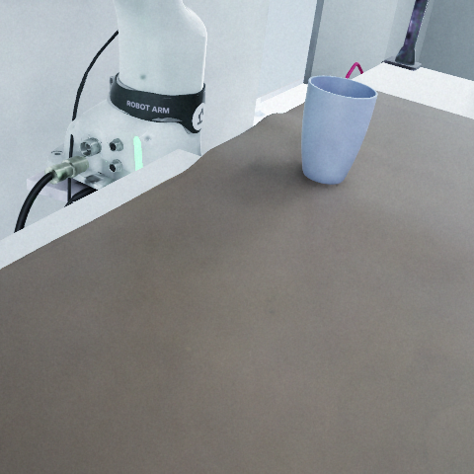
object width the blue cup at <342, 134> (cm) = 7
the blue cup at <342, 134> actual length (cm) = 12
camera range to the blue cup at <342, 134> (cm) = 63
